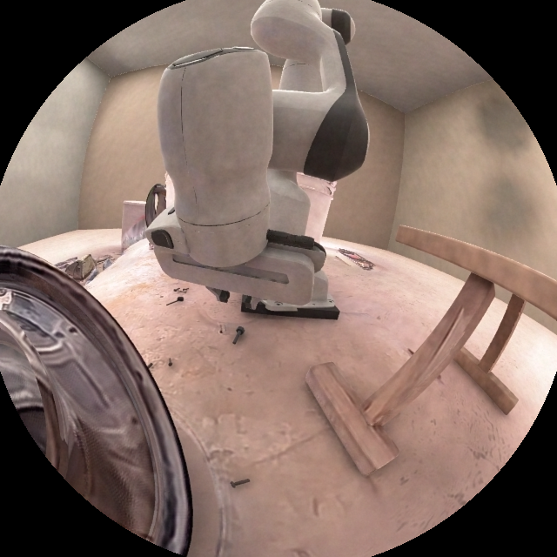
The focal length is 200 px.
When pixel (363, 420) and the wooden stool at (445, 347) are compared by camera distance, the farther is pixel (363, 420).
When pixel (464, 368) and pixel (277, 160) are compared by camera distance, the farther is pixel (464, 368).
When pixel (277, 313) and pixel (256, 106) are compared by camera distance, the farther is pixel (277, 313).
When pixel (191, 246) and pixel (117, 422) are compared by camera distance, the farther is pixel (191, 246).
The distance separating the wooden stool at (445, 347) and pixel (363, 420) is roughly 0.11 metres.
